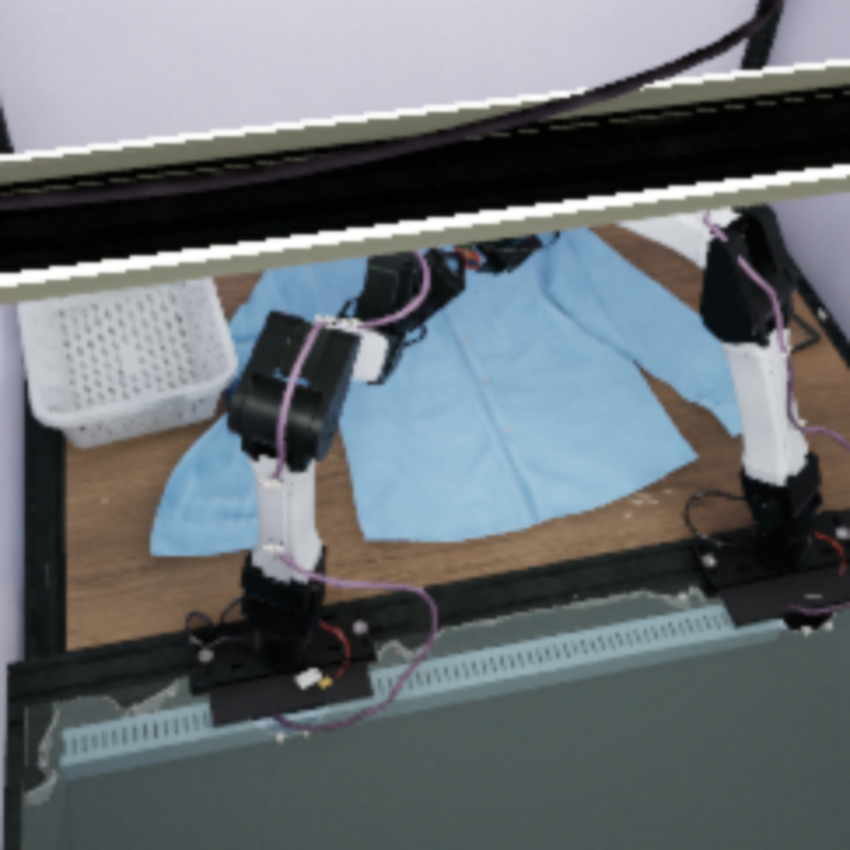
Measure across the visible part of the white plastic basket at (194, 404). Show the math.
True size ≈ 26.7 cm
Edges: (28, 378), (234, 350)
Size in the image = sqrt((234 - 28)^2 + (378 - 350)^2) = 208 px
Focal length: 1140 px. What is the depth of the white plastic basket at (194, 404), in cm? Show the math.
Distance = focal length * true size / size in the image = 1140 * 26.7 / 208 = 146.3 cm
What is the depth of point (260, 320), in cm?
168.9
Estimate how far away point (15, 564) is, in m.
1.437
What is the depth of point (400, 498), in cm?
146.8
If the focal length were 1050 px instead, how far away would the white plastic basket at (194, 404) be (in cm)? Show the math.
Distance = focal length * true size / size in the image = 1050 * 26.7 / 208 = 134.8 cm
